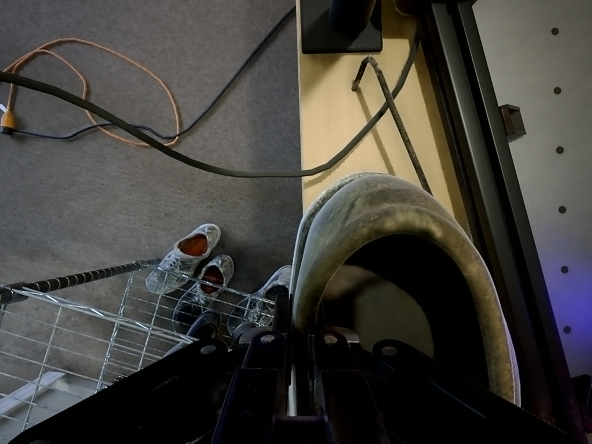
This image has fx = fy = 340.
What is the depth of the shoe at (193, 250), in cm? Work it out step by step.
Actual size ≈ 9.3 cm
Opposite edges: (179, 239), (203, 258)
Size in the image = √((203 − 179)² + (258 − 239)²) = 31 px
Depth = focal length × actual size / size in the image = 340 × 9.3 / 31 = 102.0 cm
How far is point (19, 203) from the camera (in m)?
1.10
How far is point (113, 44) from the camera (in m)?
1.11
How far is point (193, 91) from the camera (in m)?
1.11
